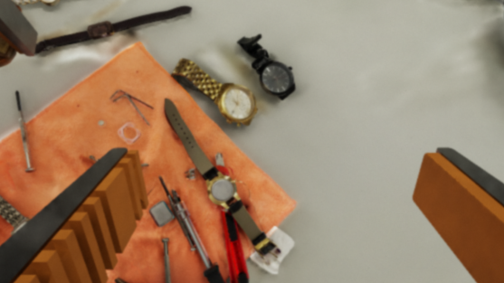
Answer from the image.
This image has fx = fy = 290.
1. Is the small white rectangle @ (283, 244) leftwards compared to the claw? True or false?
false
2. Is the red cutter knife @ (232, 238) leftwards compared to the claw? True or false?
true
3. Is the leather strap watch @ (226, 192) leftwards compared to the claw? True or false?
true
